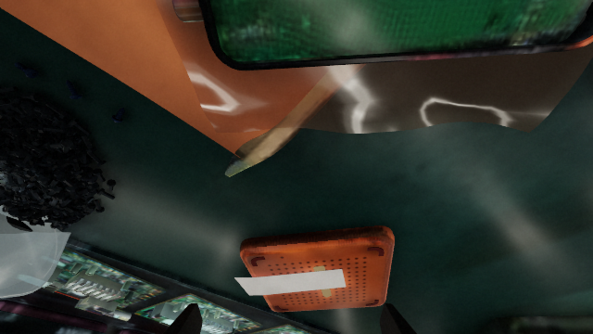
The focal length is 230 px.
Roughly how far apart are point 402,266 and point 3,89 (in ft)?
0.982

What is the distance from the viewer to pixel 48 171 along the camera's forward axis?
14.3 cm

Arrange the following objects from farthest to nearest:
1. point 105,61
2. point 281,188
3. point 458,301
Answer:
point 458,301 > point 281,188 > point 105,61

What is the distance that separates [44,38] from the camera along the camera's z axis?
0.104 m

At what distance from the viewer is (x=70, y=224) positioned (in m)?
0.179

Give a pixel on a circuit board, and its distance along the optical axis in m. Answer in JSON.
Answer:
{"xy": [104, 281], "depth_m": 0.228}

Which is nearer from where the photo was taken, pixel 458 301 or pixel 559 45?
pixel 559 45

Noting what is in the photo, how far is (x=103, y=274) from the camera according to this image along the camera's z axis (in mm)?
223

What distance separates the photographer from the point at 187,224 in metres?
0.185

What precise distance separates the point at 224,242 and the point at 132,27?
16.0cm

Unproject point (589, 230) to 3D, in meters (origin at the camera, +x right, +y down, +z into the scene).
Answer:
(0.233, 0.050, 0.184)

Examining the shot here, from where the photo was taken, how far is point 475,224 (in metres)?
0.181

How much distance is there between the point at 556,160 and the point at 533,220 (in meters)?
0.061

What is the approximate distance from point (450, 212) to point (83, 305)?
1.246 feet

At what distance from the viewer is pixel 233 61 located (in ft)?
0.274

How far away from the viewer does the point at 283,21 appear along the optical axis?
0.077 metres

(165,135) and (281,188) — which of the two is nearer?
(165,135)

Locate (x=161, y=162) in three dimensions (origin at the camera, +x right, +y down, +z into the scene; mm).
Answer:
(-85, -3, 147)

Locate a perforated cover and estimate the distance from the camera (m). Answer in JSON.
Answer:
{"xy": [332, 253], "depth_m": 0.186}
